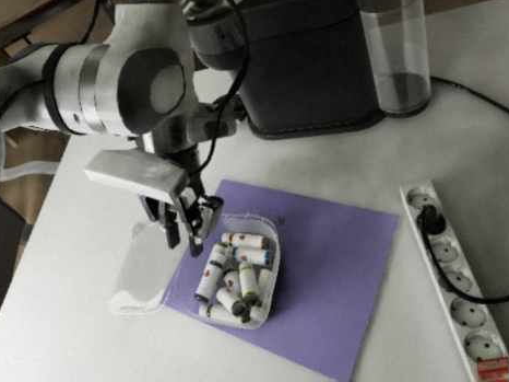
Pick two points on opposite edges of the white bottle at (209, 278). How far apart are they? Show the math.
Actual size ≈ 6.7 cm
Edges: (200, 302), (217, 261)
Size in the image = √((217 − 200)² + (302 − 261)²) = 44 px
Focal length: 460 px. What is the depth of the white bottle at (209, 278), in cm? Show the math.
Depth = focal length × actual size ÷ size in the image = 460 × 6.7 ÷ 44 = 70.0 cm
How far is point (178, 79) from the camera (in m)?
0.490
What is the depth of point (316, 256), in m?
0.714
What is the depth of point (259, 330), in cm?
67.9
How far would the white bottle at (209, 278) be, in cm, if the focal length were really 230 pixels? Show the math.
Depth = focal length × actual size ÷ size in the image = 230 × 6.7 ÷ 44 = 35.0 cm
